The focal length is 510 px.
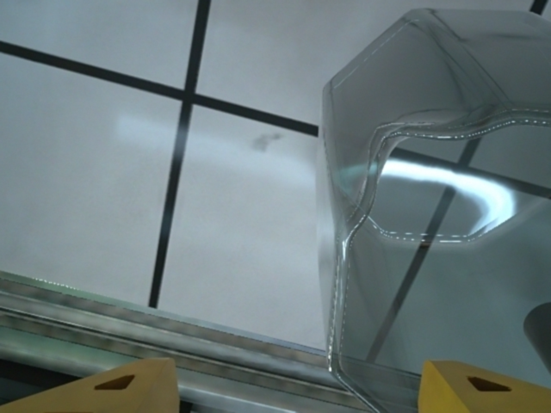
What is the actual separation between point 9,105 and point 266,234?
10.5cm

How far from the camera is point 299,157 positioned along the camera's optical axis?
0.186 metres

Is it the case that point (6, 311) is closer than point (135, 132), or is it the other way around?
point (135, 132)

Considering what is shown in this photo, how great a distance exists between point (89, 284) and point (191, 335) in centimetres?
6.2

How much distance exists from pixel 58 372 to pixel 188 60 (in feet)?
0.563

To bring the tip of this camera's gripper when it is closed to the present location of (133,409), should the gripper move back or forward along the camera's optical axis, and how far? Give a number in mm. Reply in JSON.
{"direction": "back", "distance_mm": 25}

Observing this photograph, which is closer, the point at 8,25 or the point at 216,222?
the point at 8,25

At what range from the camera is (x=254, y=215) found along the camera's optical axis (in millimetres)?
199

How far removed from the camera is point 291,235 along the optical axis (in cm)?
20.2

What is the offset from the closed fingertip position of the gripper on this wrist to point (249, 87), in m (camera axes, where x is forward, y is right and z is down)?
(0.079, -0.013, -0.073)

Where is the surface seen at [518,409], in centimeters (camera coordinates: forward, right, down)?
(7.2, 3.4, 2.8)

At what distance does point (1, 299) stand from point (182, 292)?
0.104 meters

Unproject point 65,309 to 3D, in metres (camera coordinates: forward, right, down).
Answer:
(0.256, -0.105, 0.051)

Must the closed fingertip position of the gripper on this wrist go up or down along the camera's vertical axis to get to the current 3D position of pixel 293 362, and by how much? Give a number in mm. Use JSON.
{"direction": "down", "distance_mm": 47}

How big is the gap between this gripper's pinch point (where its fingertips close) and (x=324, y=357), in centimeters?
18.0

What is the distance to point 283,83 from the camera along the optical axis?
17.3 cm

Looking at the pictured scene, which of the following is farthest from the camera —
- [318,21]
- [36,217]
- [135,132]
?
[36,217]

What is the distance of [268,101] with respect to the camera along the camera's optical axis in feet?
0.580

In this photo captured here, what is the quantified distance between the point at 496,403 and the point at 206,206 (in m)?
0.141

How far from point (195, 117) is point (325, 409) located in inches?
6.30

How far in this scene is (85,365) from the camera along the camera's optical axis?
0.245 metres

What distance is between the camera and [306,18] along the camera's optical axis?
163mm

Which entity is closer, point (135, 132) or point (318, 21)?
point (318, 21)

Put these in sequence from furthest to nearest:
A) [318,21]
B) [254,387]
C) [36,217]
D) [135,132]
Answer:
[254,387] > [36,217] > [135,132] > [318,21]

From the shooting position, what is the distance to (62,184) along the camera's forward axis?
0.653 feet

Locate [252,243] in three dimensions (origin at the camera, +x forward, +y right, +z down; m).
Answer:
(0.205, -0.009, 0.015)

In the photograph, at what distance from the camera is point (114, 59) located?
17.4cm
